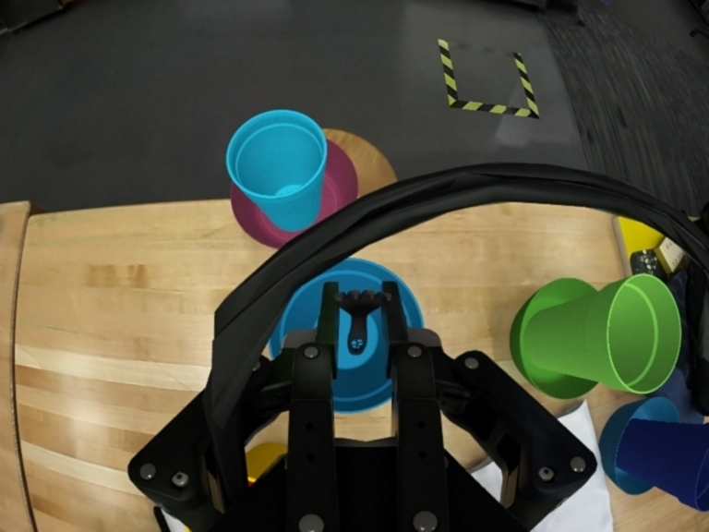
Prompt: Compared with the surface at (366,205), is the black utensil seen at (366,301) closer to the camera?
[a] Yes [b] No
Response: [b] No

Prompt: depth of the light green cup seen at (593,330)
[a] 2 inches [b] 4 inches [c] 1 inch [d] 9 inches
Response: [d] 9 inches

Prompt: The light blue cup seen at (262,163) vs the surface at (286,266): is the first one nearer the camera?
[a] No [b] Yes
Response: [a] No

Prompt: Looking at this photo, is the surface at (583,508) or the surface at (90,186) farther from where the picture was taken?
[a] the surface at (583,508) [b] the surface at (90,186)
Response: [b] the surface at (90,186)

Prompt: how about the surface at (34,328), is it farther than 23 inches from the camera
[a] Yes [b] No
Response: [b] No

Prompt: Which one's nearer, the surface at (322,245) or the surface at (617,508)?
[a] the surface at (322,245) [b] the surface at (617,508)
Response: [a] the surface at (322,245)

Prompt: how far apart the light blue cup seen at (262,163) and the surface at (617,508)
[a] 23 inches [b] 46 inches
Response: [a] 23 inches

